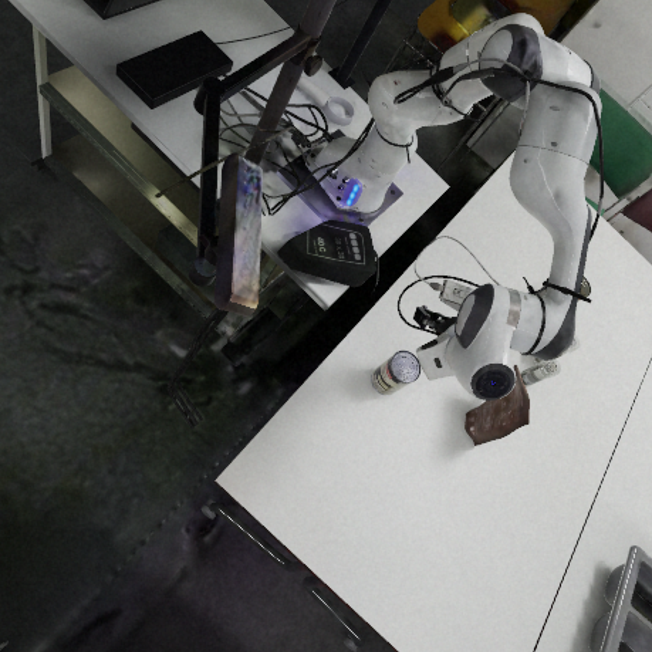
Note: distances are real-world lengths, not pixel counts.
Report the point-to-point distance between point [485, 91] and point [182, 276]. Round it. 1.2 m
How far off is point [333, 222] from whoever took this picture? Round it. 1.3 m
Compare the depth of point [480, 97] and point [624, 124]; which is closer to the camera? Point [480, 97]
